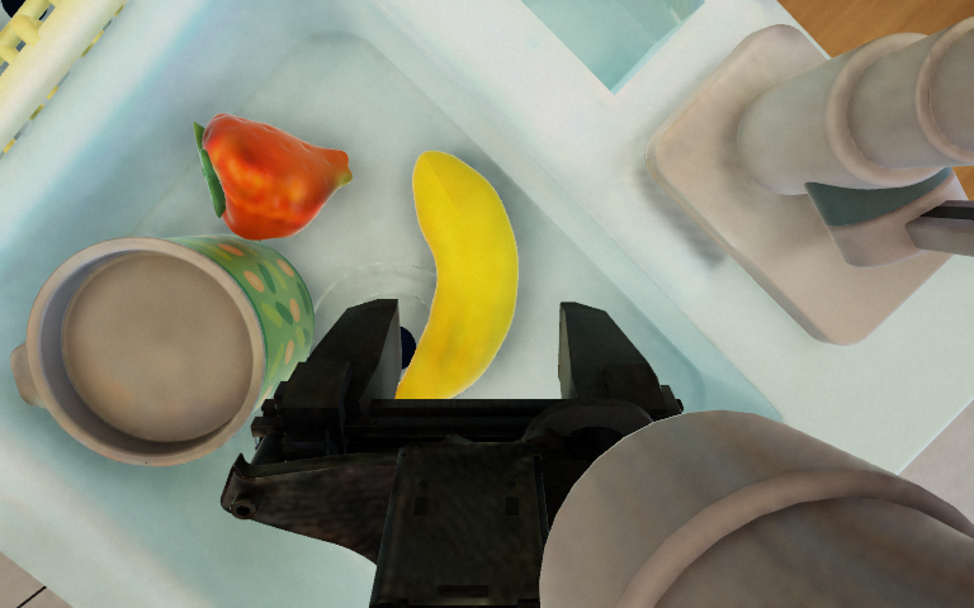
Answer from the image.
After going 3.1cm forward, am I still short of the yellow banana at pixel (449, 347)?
No.
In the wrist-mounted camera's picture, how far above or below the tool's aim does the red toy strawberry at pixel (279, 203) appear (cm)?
up: 3.5
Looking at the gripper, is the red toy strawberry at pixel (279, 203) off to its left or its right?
left
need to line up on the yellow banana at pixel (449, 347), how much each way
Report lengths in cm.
left: 1.0 / down: 1.2
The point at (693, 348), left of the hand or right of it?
right
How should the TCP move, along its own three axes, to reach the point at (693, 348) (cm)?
right: 7.0 / down: 1.3 / forward: 1.4
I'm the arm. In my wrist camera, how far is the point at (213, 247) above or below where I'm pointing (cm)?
up: 2.3
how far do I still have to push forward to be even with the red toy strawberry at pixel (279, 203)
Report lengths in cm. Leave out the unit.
1.7
